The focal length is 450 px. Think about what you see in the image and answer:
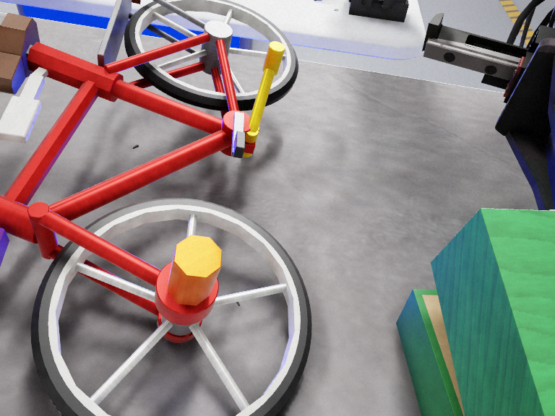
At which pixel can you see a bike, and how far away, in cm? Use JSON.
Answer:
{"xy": [36, 220], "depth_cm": 15.7}

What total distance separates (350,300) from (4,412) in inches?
5.30

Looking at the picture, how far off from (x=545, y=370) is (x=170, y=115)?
0.183 meters

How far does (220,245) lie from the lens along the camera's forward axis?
213mm

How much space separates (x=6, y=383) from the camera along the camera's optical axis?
0.516 ft

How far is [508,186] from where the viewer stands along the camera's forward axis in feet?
0.880

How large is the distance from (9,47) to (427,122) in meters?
0.252

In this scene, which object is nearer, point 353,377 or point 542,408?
point 542,408

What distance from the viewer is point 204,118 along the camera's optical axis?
0.723 feet

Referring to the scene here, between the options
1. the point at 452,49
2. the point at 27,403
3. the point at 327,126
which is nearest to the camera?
the point at 27,403

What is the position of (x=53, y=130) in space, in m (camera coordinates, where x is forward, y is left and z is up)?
(0.193, 0.096, 0.033)

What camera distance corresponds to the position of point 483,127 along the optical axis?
0.316 m

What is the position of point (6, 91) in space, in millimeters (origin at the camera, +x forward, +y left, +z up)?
(206, 124, 53)

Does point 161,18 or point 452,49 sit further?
point 161,18

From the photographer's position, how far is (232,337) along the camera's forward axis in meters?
0.178

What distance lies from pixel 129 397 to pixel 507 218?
0.136m

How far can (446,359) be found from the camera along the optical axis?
15.3 centimetres

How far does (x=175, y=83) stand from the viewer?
0.230m

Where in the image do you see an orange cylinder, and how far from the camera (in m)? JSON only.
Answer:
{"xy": [195, 283], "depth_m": 0.134}

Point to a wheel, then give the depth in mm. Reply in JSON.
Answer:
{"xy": [53, 293], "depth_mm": 155}
